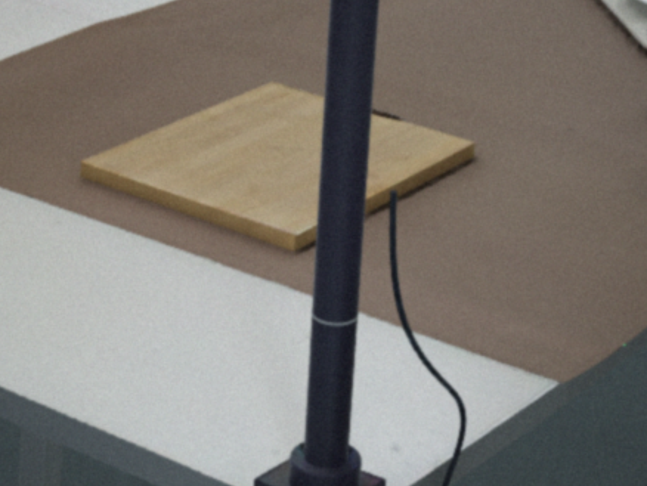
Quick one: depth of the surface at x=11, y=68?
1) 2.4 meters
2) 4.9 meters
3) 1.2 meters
1
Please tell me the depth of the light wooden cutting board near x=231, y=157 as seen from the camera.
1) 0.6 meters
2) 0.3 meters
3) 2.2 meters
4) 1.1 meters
3
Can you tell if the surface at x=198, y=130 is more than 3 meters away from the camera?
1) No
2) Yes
1
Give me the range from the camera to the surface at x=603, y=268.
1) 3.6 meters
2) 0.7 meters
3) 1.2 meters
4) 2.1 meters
4
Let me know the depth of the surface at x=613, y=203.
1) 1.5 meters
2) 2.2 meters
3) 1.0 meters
2
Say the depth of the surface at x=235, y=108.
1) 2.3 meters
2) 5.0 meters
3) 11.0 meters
1
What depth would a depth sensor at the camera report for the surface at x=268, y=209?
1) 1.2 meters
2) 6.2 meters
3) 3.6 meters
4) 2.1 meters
4
